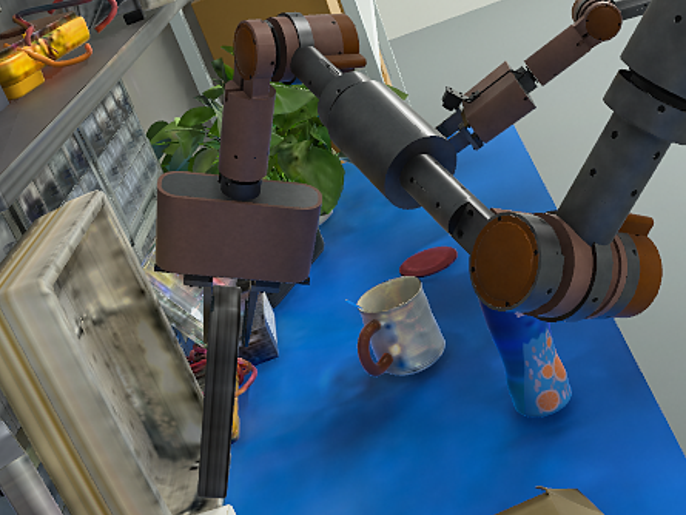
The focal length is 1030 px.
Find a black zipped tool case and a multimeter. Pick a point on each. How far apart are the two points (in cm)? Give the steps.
Black zipped tool case: pixel (219, 393), depth ≈ 100.0 cm
Multimeter: pixel (23, 76), depth ≈ 107.8 cm
Difference across the image ≈ 38.9 cm
Depth difference = 107.8 - 100.0 = 7.8 cm
Total distance = √(difference across the image² + depth difference²) = √(38.9² + 7.8²) = 39.7 cm
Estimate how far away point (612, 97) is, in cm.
61.6
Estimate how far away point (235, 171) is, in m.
0.89
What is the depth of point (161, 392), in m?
1.16
